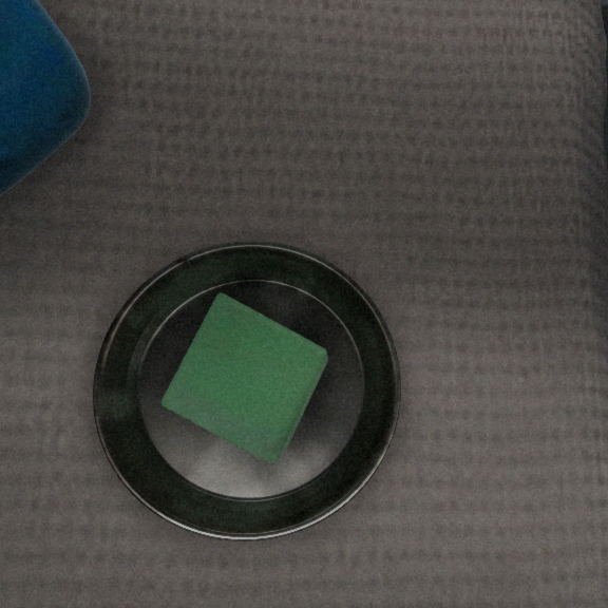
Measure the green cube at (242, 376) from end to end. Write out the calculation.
Physical span ≈ 5.5 cm
Endpoints: (189, 347), (304, 410)
Apparent span = √((304 - 189)² + (410 - 347)²) = 131 px
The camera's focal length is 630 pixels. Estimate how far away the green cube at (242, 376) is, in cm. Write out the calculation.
Distance = focal length · physical span / apparent span = 630 · 5.5 / 131 = 26.5 cm
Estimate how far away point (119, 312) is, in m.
0.298
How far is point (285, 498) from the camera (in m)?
0.304
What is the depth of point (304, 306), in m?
0.323
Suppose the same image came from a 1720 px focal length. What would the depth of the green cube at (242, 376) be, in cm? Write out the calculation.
Distance = focal length · physical span / apparent span = 1720 · 5.5 / 131 = 72.2 cm
